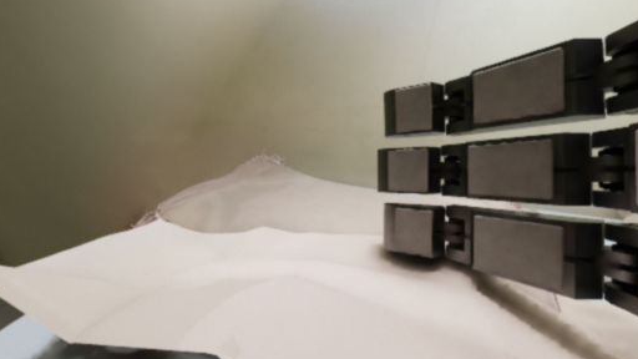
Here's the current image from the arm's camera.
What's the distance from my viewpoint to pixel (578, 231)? 9.9cm
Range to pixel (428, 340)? 8.7cm
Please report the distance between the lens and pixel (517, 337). 9.6cm
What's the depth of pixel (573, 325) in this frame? 12.2cm
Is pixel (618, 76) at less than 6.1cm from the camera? no
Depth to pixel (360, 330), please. 8.6cm
